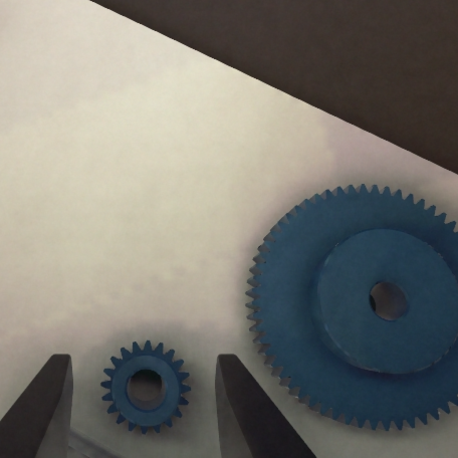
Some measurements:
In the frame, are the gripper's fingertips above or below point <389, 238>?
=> Below.
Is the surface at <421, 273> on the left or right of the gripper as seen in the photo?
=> Right.
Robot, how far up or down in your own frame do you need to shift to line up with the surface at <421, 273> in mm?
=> Up 17 mm.
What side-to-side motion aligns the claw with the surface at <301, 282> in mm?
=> Right 40 mm.
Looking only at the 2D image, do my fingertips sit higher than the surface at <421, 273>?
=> No.
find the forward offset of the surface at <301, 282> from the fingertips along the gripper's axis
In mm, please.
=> 21 mm.
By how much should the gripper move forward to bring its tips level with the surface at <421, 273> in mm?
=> 15 mm.
